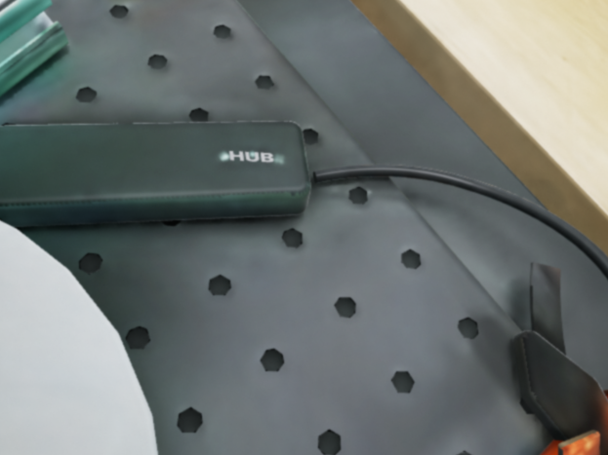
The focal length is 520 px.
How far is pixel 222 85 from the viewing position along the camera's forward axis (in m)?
0.172

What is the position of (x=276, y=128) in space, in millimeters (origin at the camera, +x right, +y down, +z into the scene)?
(-8, -29, 152)

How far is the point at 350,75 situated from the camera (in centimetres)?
19.2

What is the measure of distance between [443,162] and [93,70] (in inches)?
4.77

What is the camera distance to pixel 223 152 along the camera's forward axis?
147mm

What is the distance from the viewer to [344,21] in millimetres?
202

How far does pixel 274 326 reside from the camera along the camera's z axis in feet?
0.466

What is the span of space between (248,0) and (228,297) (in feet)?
0.400

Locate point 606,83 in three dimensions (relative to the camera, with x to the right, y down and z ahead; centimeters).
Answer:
(12.7, -6.0, 21.7)

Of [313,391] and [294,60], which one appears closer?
[313,391]

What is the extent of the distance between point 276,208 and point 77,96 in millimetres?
75

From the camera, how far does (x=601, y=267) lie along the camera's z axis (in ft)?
0.442

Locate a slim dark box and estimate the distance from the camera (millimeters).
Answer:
[94, 164], 141 millimeters

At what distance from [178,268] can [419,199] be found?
82 mm

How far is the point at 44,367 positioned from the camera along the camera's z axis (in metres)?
0.068

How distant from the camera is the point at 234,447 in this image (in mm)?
129

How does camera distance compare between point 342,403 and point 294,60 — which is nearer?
point 342,403

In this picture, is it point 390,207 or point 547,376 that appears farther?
point 390,207
